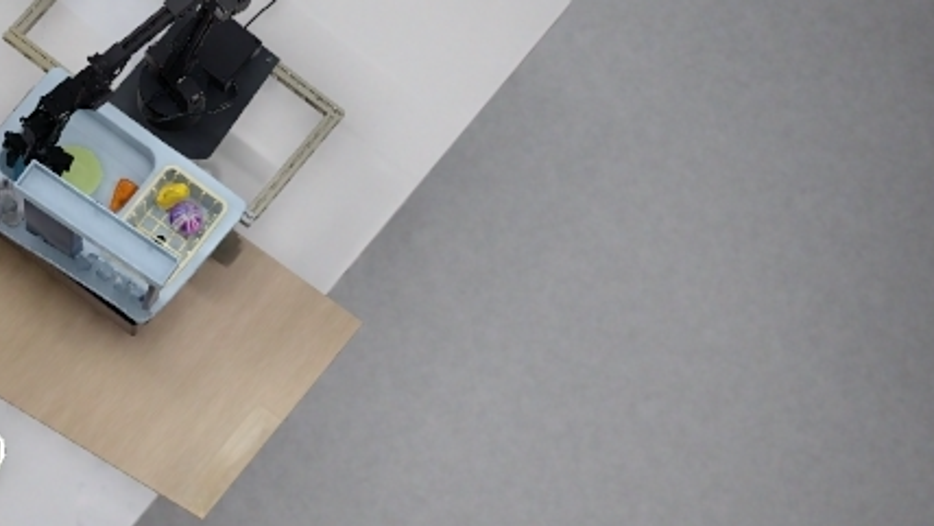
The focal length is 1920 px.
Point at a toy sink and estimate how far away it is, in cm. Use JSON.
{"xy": [66, 217], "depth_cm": 248.4}
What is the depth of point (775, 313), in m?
3.662
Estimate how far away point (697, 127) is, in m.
3.742
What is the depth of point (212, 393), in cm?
276.5
